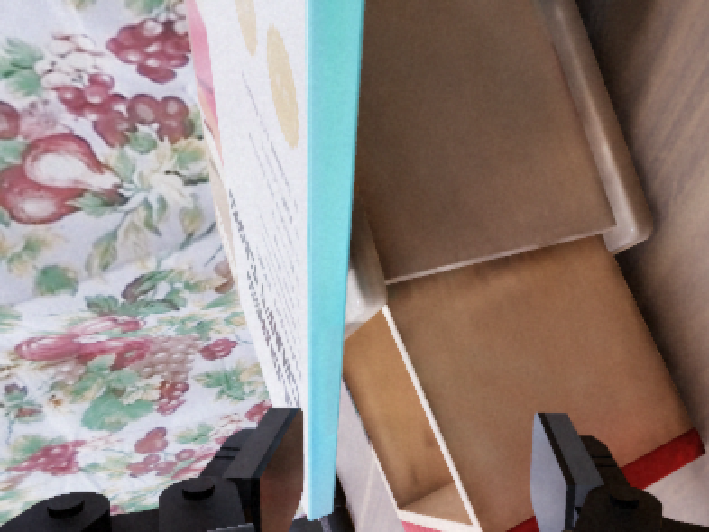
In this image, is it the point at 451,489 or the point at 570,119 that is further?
the point at 451,489

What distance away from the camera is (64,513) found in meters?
0.11

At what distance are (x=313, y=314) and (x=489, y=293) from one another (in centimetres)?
6.2

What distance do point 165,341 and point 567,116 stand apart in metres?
0.63

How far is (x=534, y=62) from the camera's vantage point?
254mm

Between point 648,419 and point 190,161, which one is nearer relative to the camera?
point 648,419

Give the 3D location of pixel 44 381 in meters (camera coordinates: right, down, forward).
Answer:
(-0.325, 0.122, 0.782)

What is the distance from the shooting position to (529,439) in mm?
228

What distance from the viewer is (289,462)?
14.6 centimetres

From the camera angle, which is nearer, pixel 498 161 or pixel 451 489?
pixel 498 161

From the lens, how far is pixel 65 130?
1.861ft

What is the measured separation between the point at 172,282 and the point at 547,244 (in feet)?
1.67

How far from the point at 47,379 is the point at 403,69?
26.16 inches

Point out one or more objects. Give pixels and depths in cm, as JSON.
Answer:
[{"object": "coloured craft card pack", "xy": [257, 89], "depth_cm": 21.9}]

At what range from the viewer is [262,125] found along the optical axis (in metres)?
0.22

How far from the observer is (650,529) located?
0.10 m

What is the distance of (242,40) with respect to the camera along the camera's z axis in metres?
0.22

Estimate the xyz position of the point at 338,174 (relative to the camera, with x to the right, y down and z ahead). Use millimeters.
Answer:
(-4, -24, 181)
